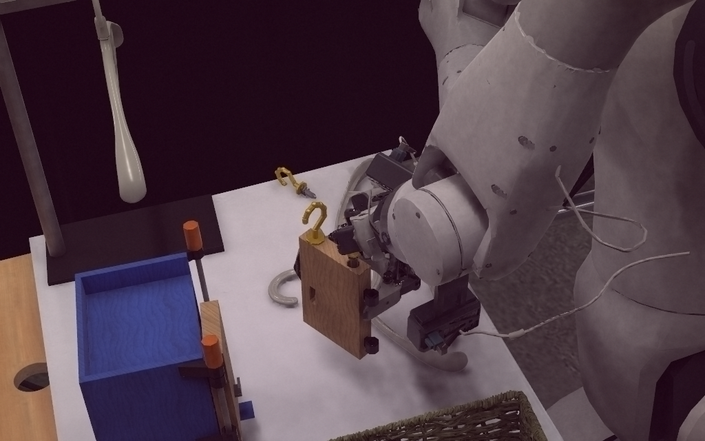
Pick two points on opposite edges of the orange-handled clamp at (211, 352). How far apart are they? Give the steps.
Real span ≈ 3.2 cm
Opposite edges: (208, 334), (215, 368)
Span in pixels = √((215 - 208)² + (368 - 334)²) = 35 px
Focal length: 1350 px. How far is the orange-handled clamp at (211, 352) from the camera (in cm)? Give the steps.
Distance from the camera = focal length · real span / span in pixels = 1350 · 3.2 / 35 = 123.4 cm
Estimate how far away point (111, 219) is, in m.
1.757
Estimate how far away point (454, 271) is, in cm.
104.1
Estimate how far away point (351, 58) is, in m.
2.776
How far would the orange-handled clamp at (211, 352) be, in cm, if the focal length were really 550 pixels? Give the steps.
Distance from the camera = focal length · real span / span in pixels = 550 · 3.2 / 35 = 50.3 cm
